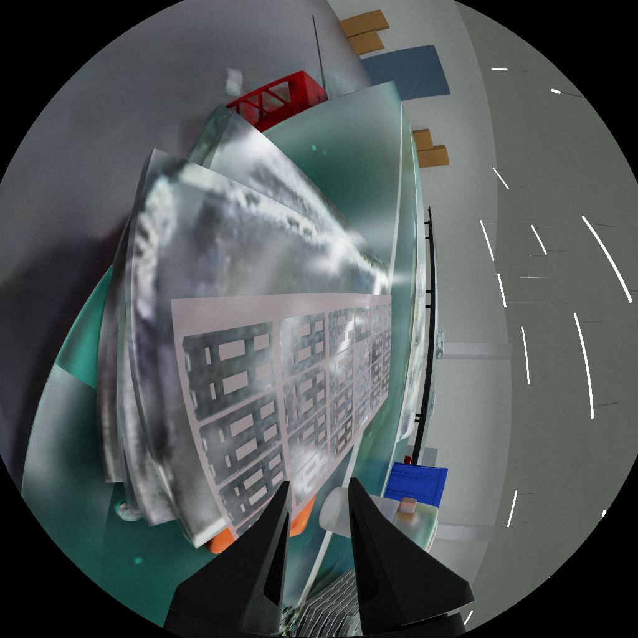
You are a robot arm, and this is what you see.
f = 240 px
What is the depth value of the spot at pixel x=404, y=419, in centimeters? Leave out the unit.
82.8
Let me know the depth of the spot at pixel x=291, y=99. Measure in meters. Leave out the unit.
0.700
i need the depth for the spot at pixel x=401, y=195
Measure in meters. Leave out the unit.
0.929
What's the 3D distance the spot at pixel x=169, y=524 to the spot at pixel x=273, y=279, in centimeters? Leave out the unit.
19.9
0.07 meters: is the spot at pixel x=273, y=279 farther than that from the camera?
Yep.
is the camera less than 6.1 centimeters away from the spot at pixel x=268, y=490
Nope.
